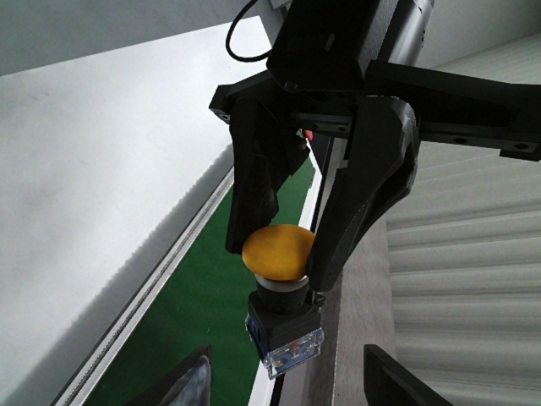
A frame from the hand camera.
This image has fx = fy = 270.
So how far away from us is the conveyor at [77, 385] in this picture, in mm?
About 148 millimeters.
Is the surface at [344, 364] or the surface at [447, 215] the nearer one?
The surface at [344, 364].
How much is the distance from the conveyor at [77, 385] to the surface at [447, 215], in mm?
About 1598 millimeters.
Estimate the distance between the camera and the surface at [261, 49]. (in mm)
About 622 millimeters.
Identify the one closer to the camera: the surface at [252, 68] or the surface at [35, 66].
The surface at [252, 68].
